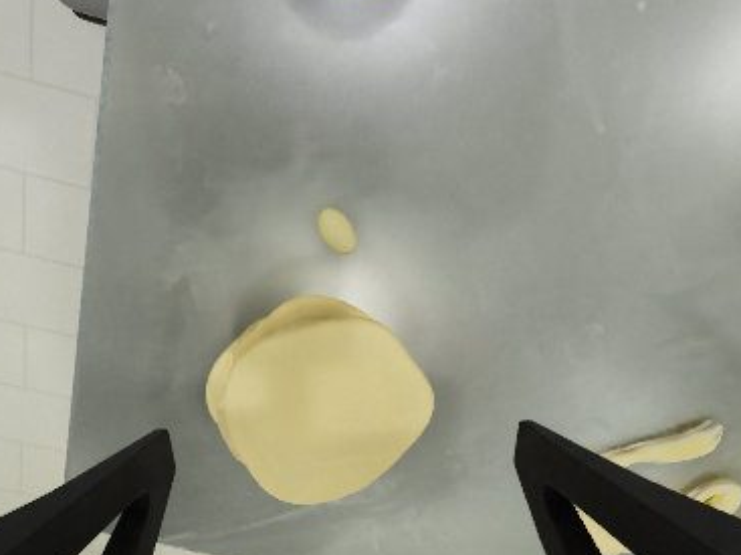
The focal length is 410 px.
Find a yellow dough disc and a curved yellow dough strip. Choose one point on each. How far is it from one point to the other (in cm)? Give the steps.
Yellow dough disc: at (328, 418), depth ≈ 15.6 cm
Curved yellow dough strip: at (701, 436), depth ≈ 19.1 cm
Gap in the image plane ≈ 17.3 cm
Depth gap = 19.1 − 15.6 = 3.5 cm
Straight-line distance = √(gap in the image plane² + depth gap²) = √(17.3² + 3.5²) = 17.7 cm
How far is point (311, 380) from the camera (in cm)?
15.1
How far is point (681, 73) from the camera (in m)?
0.146
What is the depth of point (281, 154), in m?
0.157
